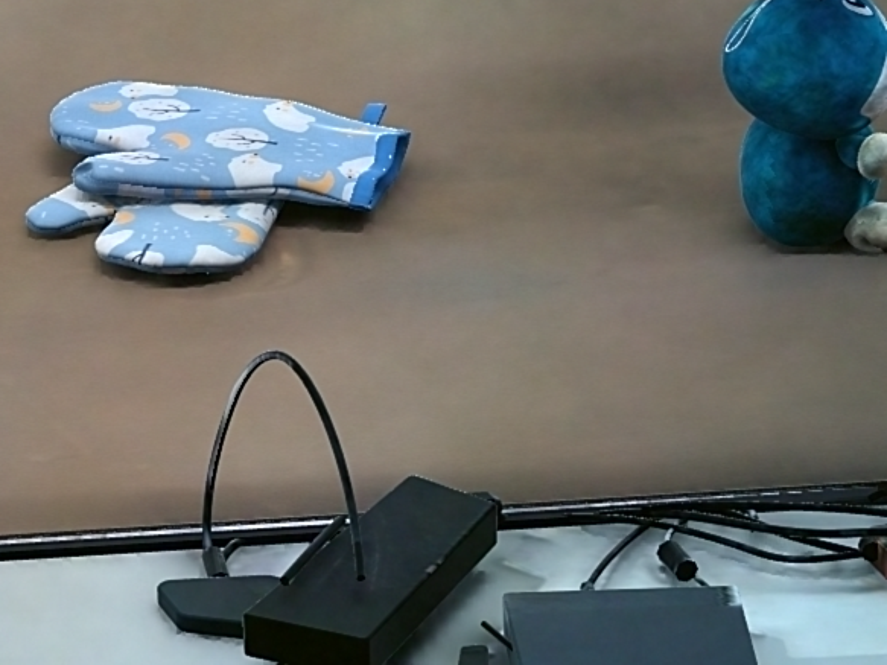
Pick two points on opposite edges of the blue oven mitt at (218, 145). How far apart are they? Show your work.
Actual size: about 25.6 cm
Opposite edges: (51, 132), (403, 161)
Size in pixels = sqrt((403 - 51)^2 + (161 - 132)^2) = 353 px
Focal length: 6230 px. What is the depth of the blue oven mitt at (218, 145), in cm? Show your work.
Distance = focal length * actual size / size in pixels = 6230 * 25.6 / 353 = 451.8 cm
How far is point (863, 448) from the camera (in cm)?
410.0
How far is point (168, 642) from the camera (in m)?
3.920
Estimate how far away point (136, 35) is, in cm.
477.5
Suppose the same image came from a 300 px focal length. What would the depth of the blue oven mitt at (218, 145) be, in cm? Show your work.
Distance = focal length * actual size / size in pixels = 300 * 25.6 / 353 = 21.8 cm
